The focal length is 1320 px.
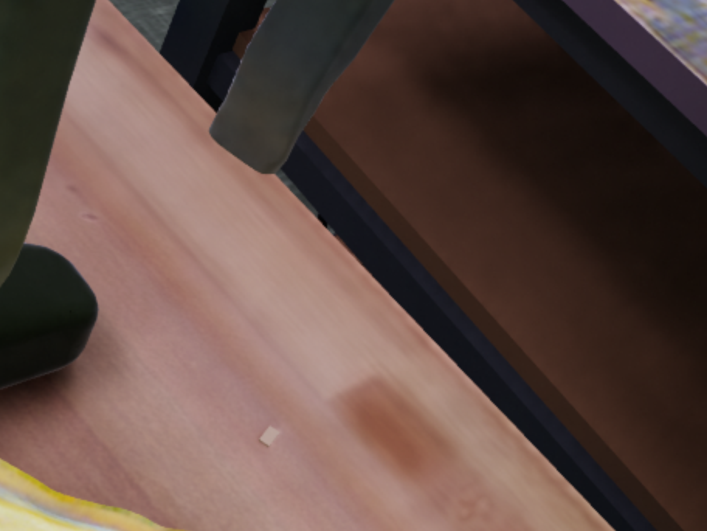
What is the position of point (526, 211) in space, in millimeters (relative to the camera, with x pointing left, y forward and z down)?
(-91, 687, -28)

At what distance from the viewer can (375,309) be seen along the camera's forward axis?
1.564 ft

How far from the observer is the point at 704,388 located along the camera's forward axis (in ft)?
2.107

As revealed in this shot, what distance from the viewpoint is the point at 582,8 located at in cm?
51.1

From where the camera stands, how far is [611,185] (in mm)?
732

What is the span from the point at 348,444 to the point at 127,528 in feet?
0.338

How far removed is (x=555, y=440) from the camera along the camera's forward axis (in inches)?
23.65

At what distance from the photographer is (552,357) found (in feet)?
2.027

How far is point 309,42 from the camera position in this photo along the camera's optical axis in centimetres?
29.1

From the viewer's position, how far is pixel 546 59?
2.620ft

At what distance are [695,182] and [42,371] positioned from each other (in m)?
0.481

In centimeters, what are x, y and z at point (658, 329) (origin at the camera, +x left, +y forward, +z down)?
(-15.4, 66.0, 3.3)

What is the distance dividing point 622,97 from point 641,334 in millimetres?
170

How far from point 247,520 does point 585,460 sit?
0.806ft

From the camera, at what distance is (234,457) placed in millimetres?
409

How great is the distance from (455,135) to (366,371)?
0.281m

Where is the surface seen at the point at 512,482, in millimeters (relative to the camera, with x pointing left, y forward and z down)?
(-53, 444, 72)
